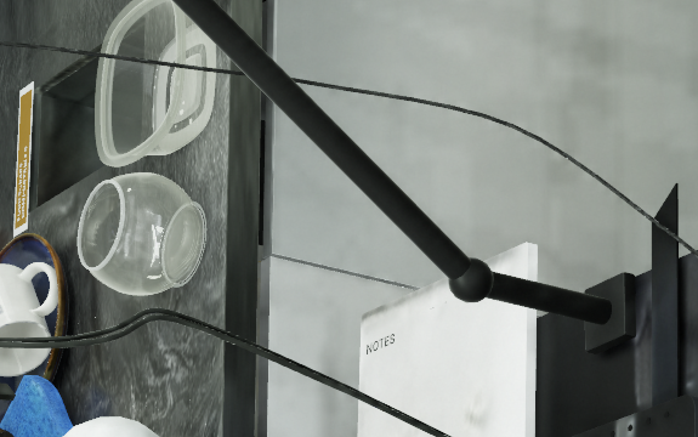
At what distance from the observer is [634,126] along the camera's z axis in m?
3.796

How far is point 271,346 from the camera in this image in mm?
3442

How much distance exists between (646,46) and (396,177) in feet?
1.333

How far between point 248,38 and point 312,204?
679mm

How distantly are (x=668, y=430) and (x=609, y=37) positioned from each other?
951mm

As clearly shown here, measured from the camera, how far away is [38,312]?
3.683m

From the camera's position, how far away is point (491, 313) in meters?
3.219

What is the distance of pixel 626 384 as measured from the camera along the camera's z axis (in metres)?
3.034

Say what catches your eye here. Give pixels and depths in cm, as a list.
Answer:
- clear round bowl (131, 250): 342.5 cm

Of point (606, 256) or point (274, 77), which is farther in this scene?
point (606, 256)

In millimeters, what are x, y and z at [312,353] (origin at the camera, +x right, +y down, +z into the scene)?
(-37, 136, 3467)

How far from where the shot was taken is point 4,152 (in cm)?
392.2

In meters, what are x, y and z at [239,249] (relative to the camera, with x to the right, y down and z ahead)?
(-0.109, 0.031, 3.446)

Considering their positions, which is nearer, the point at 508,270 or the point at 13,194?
the point at 508,270

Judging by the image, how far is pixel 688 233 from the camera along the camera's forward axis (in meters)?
3.794

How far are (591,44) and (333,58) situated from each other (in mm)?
352

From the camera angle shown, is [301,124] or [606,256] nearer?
[301,124]

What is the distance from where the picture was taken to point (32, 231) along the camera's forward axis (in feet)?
12.530
